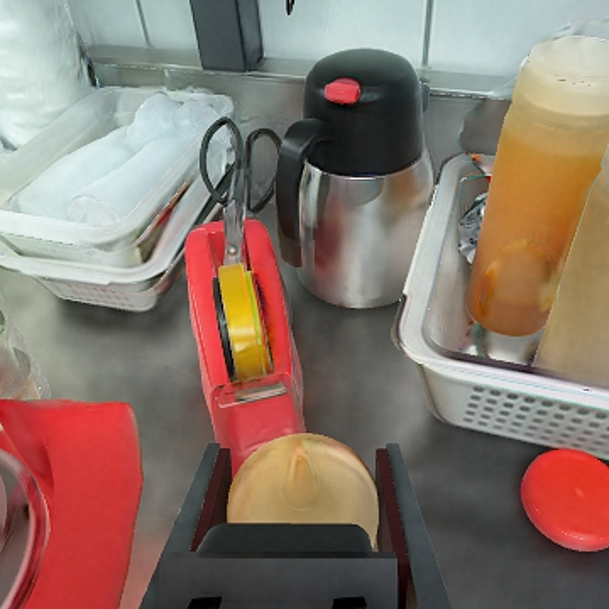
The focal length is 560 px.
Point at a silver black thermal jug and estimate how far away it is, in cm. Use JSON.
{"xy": [352, 139], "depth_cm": 40.8}
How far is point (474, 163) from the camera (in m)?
0.501
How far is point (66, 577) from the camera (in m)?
0.263
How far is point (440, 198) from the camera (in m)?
0.460
